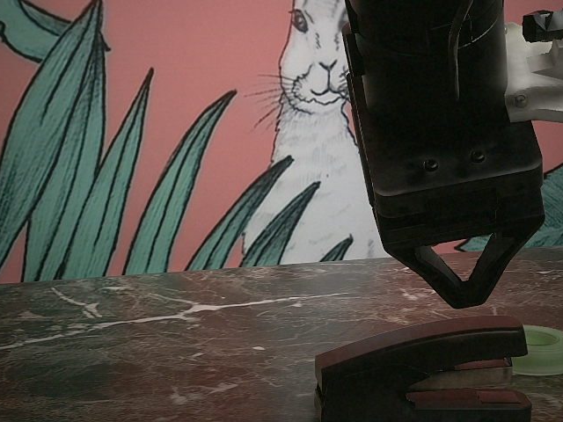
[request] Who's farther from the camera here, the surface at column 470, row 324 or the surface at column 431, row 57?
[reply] the surface at column 470, row 324
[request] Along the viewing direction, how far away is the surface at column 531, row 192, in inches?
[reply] 24.3 inches
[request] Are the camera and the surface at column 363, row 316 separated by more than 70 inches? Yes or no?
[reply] no
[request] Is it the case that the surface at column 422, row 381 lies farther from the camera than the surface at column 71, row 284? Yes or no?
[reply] no
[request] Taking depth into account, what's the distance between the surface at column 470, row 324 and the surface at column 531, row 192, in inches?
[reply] 5.6 inches
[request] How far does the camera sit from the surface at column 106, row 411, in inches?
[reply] 29.4 inches
